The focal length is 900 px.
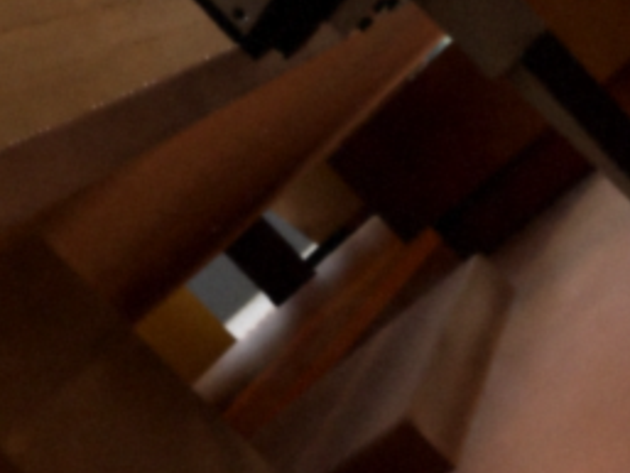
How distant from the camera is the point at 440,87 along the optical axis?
13.93 inches

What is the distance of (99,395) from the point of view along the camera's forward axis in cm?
18.7

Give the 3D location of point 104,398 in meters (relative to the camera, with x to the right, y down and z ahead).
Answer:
(-0.041, 0.032, 0.187)

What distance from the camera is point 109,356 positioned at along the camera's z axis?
7.64 inches

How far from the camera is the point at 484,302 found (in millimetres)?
283

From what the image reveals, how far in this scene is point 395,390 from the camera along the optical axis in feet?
0.79

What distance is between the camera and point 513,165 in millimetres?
365

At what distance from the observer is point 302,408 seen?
0.33m

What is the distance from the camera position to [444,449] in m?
0.22

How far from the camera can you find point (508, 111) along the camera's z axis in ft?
1.14
